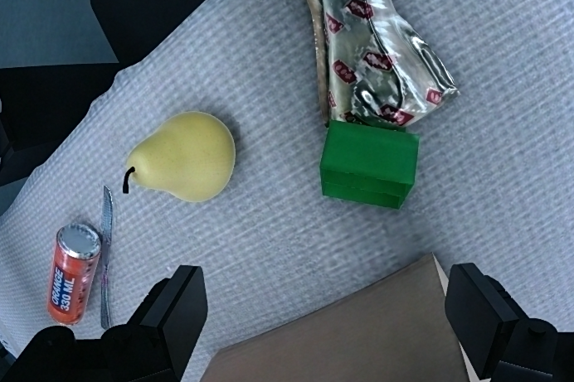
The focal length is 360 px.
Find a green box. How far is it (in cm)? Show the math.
Position in the image: (361, 171)
Opposite edges: (322, 153), (415, 170)
Span in pixels = √((415 - 322)² + (170 - 153)²) = 95 px
True span ≈ 6.3 cm
Distance = focal length · true span / span in pixels = 360 · 6.3 / 95 = 23.9 cm
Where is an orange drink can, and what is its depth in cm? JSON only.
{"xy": [66, 263], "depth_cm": 32.2}
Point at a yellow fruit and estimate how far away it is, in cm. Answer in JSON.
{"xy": [193, 159], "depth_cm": 25.2}
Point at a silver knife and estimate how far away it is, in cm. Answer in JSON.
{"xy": [108, 222], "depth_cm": 36.1}
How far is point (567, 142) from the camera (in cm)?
26.1
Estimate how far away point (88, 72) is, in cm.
59.4
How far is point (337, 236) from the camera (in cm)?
31.6
